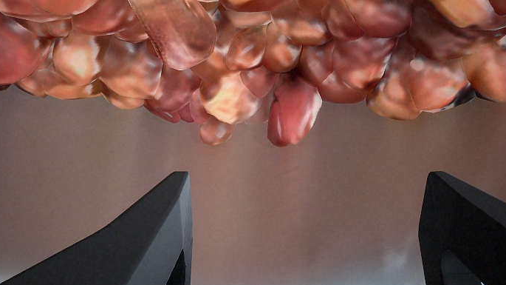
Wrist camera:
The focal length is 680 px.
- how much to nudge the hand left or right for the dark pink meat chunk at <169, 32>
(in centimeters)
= left: 3.8
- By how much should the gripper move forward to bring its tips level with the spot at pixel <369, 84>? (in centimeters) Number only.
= 14.4
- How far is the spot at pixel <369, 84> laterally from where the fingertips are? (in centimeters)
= right: 3.7
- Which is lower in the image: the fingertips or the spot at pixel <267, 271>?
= the spot at pixel <267, 271>
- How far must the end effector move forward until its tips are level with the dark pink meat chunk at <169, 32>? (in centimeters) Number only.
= 11.9
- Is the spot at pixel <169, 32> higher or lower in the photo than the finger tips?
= higher
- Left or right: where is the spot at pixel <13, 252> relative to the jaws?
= left
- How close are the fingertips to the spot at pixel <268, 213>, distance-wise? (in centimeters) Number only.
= 14.8
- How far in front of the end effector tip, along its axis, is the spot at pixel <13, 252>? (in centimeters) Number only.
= 8.9
